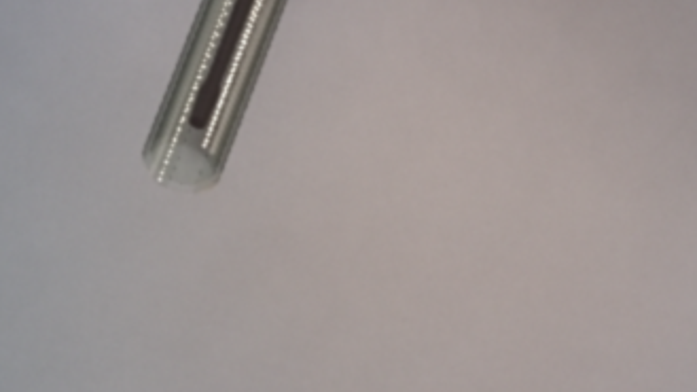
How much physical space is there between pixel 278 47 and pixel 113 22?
19 mm

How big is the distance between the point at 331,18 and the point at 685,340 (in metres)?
0.06

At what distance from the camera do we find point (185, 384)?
0.52m

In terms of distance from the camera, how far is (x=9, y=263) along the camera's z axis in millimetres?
529

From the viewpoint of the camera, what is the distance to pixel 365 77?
1.804 feet

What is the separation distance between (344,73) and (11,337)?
0.05 m

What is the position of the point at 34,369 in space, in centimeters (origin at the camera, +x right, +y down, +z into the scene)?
(-3.3, 1.8, 52.0)

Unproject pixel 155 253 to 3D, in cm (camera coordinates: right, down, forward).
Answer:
(-2.1, 0.6, 53.2)

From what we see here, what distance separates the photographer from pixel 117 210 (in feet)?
1.76

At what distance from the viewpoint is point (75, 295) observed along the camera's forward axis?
527 millimetres

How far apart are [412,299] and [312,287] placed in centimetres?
1.1

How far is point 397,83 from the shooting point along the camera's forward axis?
55.0 centimetres

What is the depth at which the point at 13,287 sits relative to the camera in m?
0.53

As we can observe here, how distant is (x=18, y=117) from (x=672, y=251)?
73 mm

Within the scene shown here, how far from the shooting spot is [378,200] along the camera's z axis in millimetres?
538

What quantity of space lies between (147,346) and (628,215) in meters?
0.06

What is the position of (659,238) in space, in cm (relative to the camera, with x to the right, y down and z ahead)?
(3.4, 0.5, 53.7)

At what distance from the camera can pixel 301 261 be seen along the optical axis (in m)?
0.53
